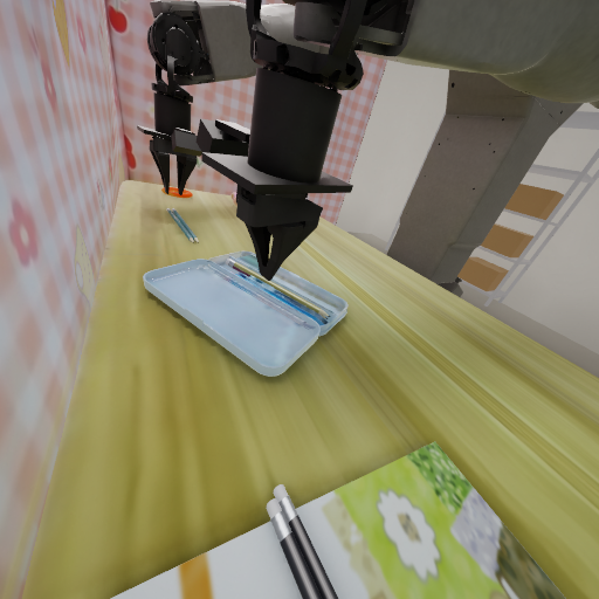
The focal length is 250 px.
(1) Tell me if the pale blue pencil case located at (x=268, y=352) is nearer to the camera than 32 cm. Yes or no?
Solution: yes
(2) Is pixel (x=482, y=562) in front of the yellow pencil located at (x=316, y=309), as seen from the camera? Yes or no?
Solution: yes
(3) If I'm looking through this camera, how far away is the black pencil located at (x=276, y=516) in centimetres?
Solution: approx. 13.0 cm
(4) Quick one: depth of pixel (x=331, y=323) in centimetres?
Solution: approx. 30.6 cm
